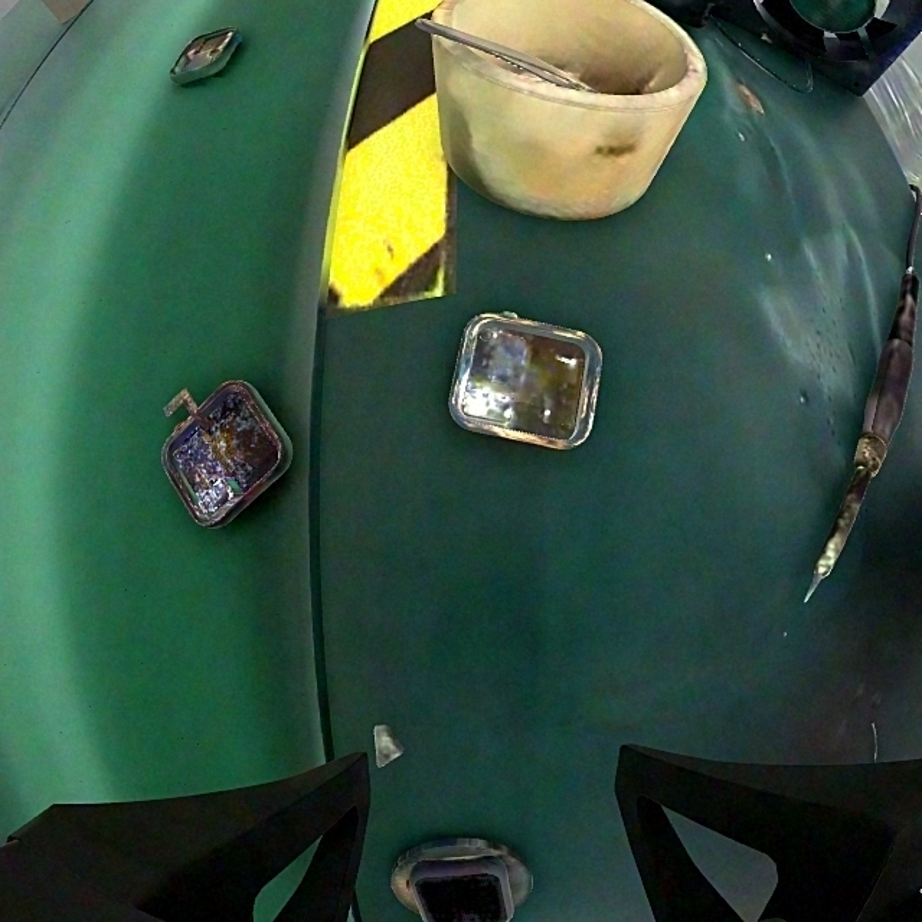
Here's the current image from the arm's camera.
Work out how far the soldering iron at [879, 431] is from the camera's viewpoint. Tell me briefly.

122 mm.

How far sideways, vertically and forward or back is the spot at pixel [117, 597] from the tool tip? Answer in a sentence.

147 mm left, 22 mm up and 51 mm forward to get there.

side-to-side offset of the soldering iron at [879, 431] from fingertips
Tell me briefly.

Around 154 mm right.

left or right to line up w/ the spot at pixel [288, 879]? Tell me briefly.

Left!

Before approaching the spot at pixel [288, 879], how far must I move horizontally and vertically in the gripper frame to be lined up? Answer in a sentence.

The sideways and vertical offset from the gripper's axis to the spot at pixel [288, 879] is 85 mm left and 111 mm down.

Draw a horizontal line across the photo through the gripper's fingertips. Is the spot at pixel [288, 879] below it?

Yes.

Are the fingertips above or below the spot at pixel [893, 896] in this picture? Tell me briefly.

In the picture, the fingertips are above the spot at pixel [893, 896].

